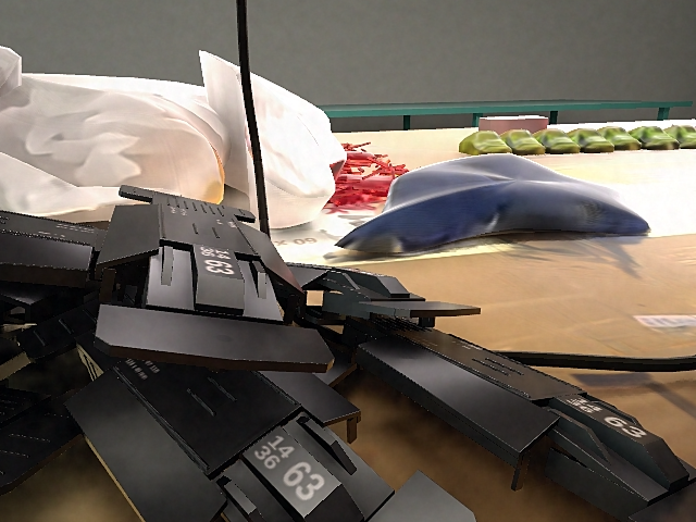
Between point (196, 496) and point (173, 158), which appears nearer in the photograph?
point (196, 496)

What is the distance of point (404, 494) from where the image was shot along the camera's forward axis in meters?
0.102

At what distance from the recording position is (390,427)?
138mm

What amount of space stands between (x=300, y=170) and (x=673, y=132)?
0.702 metres

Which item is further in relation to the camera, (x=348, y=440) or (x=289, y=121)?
(x=289, y=121)

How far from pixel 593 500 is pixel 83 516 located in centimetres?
10.8

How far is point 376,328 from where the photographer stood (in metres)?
0.148

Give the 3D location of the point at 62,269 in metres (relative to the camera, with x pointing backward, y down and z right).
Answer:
(-0.122, 0.002, -0.070)

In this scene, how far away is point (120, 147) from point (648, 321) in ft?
1.086

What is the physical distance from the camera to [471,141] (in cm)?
70.4

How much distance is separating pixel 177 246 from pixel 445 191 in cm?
20.8

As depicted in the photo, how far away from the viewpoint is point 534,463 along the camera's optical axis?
12.4 cm

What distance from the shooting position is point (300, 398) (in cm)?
11.6

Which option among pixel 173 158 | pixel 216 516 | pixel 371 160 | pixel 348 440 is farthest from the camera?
pixel 371 160

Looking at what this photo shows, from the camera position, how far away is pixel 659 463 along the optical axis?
9.5 cm

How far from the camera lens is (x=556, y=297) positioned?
22.2 cm

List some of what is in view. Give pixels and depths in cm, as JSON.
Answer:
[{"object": "blue cloth", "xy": [414, 204], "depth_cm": 27.9}, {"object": "black cable", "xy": [653, 362], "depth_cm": 15.1}, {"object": "black plastic component", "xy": [368, 294], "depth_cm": 14.4}]

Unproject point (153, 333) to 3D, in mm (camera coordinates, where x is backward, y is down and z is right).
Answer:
(-87, 13, -34)
